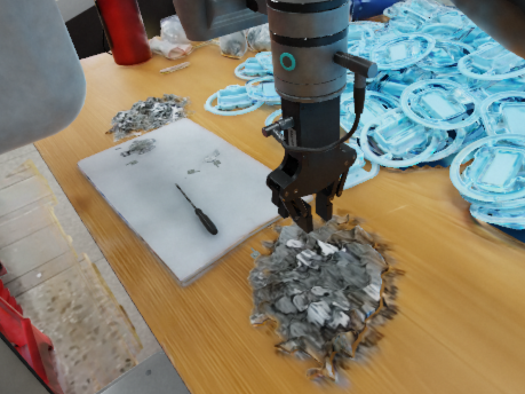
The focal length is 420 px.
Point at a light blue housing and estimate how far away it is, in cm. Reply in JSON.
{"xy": [408, 132], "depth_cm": 55.3}
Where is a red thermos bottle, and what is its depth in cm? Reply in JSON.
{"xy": [128, 28], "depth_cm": 88.8}
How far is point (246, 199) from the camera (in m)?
0.52
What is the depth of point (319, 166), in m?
0.36
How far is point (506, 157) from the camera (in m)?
0.48
